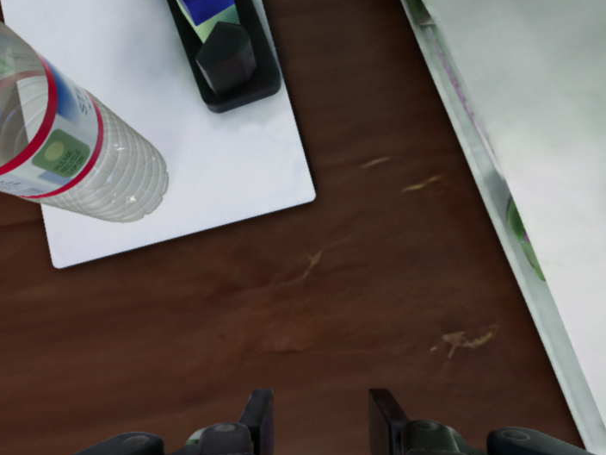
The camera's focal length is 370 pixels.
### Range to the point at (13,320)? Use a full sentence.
Relative to the camera, the point at (13,320) sits at a depth of 279 mm.

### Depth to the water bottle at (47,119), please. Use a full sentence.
Measured from the camera, the water bottle at (47,119) is 149 mm away.

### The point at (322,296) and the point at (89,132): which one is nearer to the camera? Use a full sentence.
For the point at (322,296) versus the point at (89,132), closer to the camera is the point at (89,132).

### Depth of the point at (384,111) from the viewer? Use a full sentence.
In this image, the depth of the point at (384,111) is roughly 296 mm.

